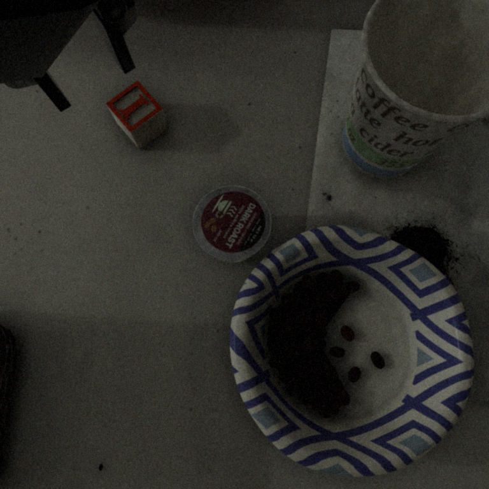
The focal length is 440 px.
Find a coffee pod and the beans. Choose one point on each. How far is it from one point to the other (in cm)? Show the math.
Coffee pod: pixel (218, 220), depth ~ 28.2 cm
Beans: pixel (333, 386), depth ~ 28.8 cm
Difference across the image ~ 13.0 cm
Depth difference = 28.8 - 28.2 = 0.6 cm
Straight-line distance = sqrt(difference across the image**2 + depth difference**2) = sqrt(13.0**2 + 0.6**2) = 13.0 cm
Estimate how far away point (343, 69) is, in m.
0.35
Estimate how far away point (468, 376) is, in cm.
26.8
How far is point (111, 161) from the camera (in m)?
0.34
